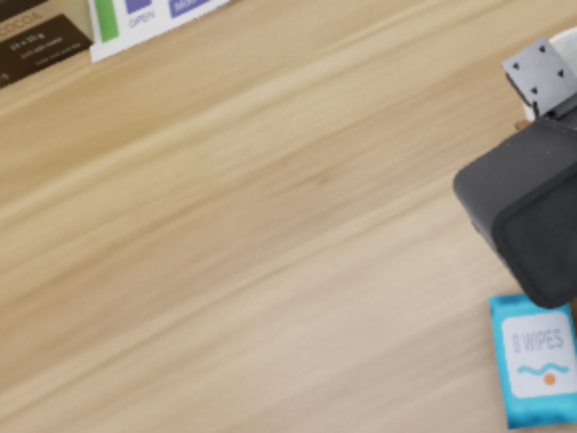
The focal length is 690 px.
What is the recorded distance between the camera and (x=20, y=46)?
0.705 meters

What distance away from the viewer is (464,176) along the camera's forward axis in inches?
13.27

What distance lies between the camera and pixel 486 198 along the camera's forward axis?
0.955 feet

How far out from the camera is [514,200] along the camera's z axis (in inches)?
10.57

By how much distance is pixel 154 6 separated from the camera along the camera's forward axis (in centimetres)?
71.7

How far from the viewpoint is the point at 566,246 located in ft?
0.891

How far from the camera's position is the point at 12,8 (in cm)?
66.0

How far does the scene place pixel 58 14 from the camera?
67.9 cm

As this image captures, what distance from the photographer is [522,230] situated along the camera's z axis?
27.0 centimetres
